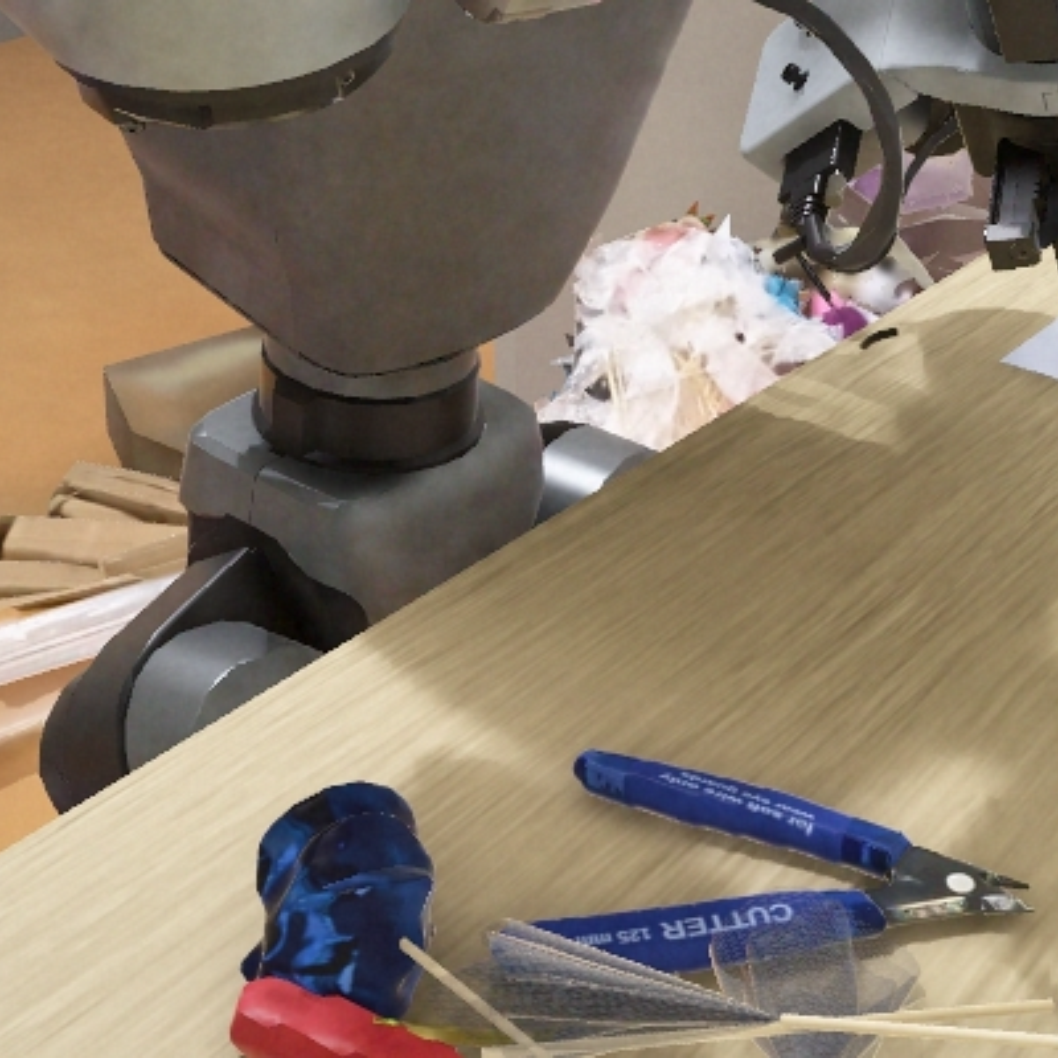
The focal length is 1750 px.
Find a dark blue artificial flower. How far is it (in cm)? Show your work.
Position in the image: (361, 929)
Endpoints: (338, 996), (371, 783)
Span in pixels = √((371 - 338)² + (996 - 783)²) = 216 px
Physical span ≈ 5.5 cm
Distance = focal length × physical span / span in pixels = 1750 × 5.5 / 216 = 44.6 cm
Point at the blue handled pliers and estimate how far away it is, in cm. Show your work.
Position in the image: (747, 805)
Endpoints: (582, 752), (972, 915)
Span in pixels = √((972 - 582)² + (915 - 752)²) = 423 px
Physical span ≈ 11.9 cm
Distance = focal length × physical span / span in pixels = 1750 × 11.9 / 423 = 49.2 cm
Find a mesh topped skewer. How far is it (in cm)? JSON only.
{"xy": [509, 1001], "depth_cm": 38.4}
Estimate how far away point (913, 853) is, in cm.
47.7
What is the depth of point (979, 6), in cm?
41.1
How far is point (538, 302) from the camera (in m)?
0.684
